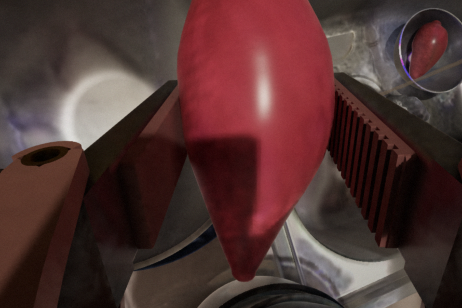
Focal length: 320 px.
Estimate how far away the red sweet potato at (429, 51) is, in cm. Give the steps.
Real span ~ 4.7 cm
Edge pixels: (412, 43), (440, 57)
Span in the image = sqrt((440 - 412)**2 + (57 - 43)**2) = 31 px
Distance = focal length * real span / span in the image = 320 * 4.7 / 31 = 48.5 cm
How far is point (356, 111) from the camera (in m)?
0.069
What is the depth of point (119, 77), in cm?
18.6
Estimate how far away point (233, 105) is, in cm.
7.1
